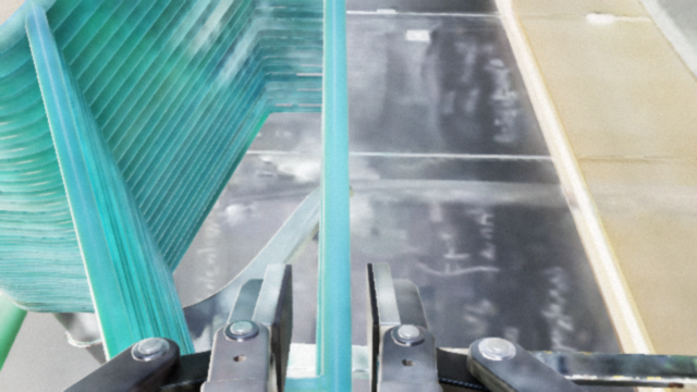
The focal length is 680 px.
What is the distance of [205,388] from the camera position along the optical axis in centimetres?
12.1

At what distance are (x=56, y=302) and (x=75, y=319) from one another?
0.284 ft

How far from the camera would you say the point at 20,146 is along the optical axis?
0.961ft

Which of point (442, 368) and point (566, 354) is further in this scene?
point (566, 354)

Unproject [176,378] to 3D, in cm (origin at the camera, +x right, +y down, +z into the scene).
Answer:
(-3.6, 3.8, 14.1)

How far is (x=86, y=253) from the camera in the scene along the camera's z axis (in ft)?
0.66

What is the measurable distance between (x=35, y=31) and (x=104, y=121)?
0.263 feet

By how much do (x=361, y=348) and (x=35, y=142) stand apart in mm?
396

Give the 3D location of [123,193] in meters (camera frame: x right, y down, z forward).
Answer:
(-0.109, -0.001, 0.328)

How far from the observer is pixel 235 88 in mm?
469

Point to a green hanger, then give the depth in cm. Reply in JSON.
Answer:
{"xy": [332, 207], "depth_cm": 21.2}

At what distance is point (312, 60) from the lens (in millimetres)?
497

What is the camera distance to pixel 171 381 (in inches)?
5.51

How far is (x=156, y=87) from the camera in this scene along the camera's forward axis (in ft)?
1.19

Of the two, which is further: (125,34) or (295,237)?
(295,237)

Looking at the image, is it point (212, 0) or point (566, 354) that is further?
point (566, 354)

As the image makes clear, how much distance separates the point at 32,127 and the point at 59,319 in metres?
0.28

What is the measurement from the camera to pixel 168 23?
0.35 meters
